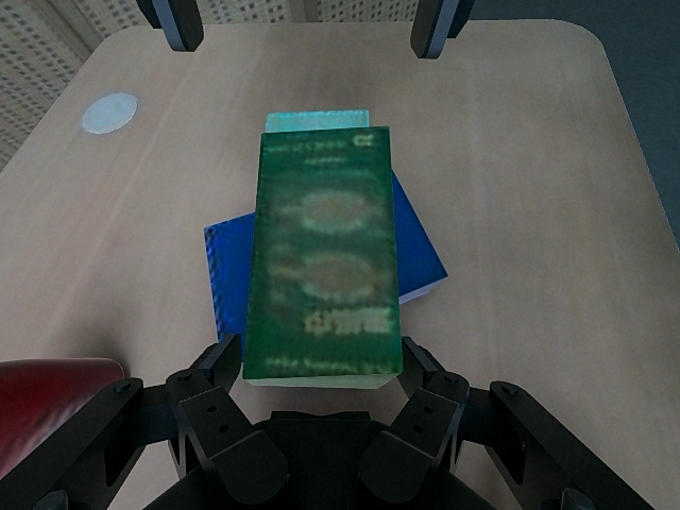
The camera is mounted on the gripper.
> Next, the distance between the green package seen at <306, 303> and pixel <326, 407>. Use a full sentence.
The real-world distance between the green package seen at <306, 303> and pixel <326, 407> is approximately 10.4 cm.
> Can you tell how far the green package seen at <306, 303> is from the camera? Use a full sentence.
The green package seen at <306, 303> sits 12.8 cm from the camera.
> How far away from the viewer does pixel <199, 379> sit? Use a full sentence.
The camera is separated from pixel <199, 379> by 8.9 cm.
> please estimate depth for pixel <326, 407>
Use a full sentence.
The distance between the lens and pixel <326, 407> is 18.4 cm.
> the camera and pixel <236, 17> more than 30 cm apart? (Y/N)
Y.
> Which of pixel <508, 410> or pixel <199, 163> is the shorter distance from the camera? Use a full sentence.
Between pixel <508, 410> and pixel <199, 163>, the lens is nearest to pixel <508, 410>.
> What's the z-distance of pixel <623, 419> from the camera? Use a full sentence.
Pixel <623, 419> has a depth from the camera of 18.1 cm.
